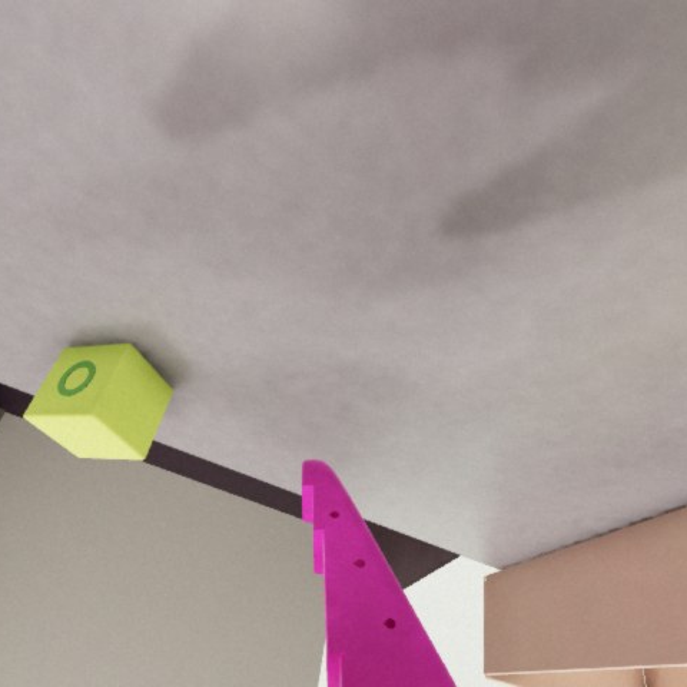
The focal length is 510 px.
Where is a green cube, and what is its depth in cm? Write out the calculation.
Pixel: (100, 418)
Opposite edges: (51, 368), (155, 431)
Span in the image = √((155 − 51)² + (431 − 368)²) = 122 px
Physical span ≈ 4.2 cm
Distance = focal length × physical span / span in the image = 510 × 4.2 / 122 = 17.6 cm
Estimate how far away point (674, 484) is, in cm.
17.8
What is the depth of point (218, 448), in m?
0.23
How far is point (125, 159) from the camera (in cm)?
11.6
